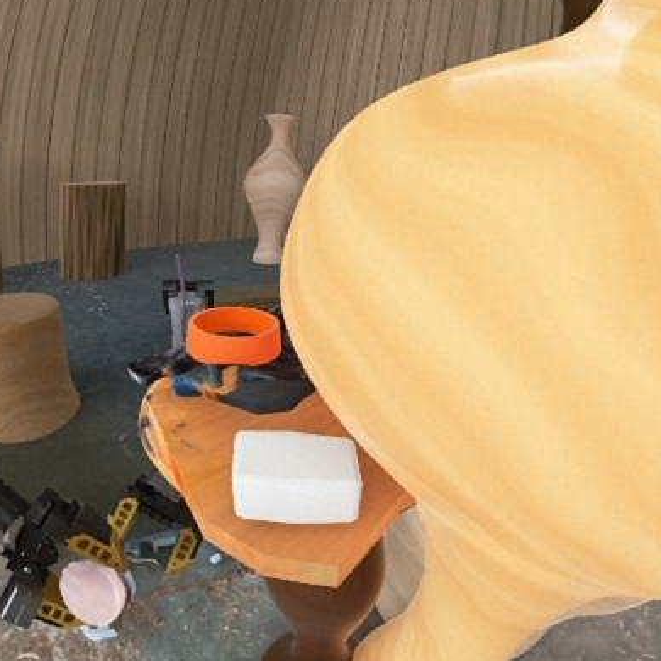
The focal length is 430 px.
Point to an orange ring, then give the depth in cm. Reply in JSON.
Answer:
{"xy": [204, 334], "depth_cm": 26.0}

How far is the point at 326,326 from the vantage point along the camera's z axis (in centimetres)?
15.8

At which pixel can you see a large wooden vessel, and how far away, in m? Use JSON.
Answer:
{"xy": [605, 394], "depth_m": 0.084}

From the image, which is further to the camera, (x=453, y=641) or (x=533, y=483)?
(x=453, y=641)

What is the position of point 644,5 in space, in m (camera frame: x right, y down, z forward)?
(0.185, -0.202, 0.153)

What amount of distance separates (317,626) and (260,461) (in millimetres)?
243

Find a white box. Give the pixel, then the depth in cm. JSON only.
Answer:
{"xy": [302, 488], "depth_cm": 17.3}

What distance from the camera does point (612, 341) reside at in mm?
83

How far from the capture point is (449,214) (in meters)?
0.114

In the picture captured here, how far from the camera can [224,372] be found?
24.0cm

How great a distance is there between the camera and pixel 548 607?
23.9cm

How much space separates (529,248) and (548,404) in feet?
0.130

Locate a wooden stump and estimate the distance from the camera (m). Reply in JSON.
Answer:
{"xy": [33, 407], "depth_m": 0.865}

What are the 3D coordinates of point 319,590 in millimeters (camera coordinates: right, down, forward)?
(-16, 208, 299)

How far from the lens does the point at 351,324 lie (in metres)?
0.143

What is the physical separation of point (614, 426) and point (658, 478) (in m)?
0.019

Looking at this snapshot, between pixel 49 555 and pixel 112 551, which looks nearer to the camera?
pixel 112 551

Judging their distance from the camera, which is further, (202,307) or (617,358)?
(202,307)

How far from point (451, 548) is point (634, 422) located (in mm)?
218

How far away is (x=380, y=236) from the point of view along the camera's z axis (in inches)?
5.27

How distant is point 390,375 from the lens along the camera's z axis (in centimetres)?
13.0
